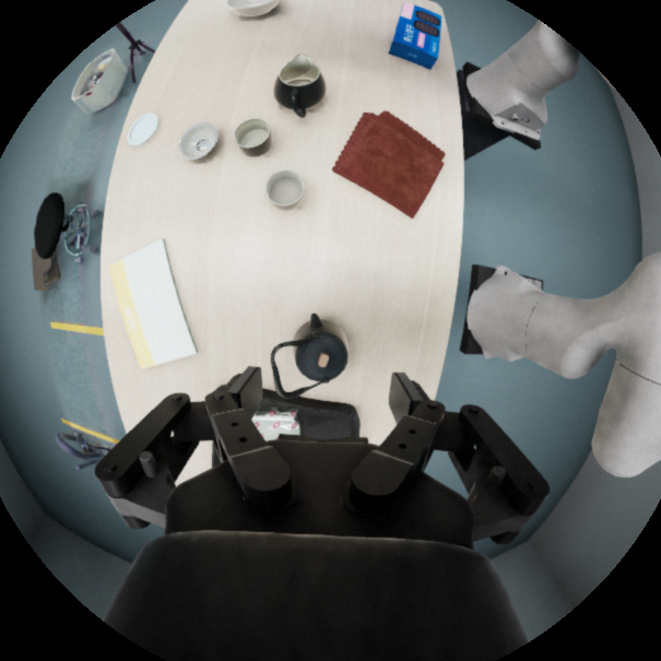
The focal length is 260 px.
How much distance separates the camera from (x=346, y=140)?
1.148 ft

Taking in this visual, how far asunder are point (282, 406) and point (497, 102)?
0.74 metres

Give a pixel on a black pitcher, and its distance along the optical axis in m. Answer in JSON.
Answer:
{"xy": [298, 91], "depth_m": 0.268}

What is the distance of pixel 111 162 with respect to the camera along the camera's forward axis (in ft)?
3.08

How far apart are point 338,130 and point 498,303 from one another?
0.40 meters

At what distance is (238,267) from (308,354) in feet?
0.60

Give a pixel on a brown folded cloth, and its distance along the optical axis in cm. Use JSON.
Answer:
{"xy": [369, 116], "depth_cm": 33.7}

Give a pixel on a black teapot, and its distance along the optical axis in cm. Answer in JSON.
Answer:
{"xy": [321, 358], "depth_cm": 36.0}

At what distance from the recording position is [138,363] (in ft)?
1.35

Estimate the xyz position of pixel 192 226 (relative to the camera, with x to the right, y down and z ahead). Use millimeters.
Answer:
(-232, -174, 364)

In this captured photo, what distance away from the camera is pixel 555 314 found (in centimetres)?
24.4

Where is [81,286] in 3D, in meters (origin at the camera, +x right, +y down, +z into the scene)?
(-1.655, -0.284, 1.109)

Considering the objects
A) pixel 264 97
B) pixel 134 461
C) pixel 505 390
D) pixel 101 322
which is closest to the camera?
pixel 134 461

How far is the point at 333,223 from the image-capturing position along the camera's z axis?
0.39m

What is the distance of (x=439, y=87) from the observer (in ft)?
1.06

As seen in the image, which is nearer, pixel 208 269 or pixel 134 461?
pixel 134 461

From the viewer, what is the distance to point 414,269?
1.363ft

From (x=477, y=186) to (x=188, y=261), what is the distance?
1578 millimetres

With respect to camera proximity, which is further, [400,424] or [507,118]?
[507,118]

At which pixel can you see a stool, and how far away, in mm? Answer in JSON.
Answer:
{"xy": [61, 223], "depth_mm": 580}

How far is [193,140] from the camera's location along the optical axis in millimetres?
311
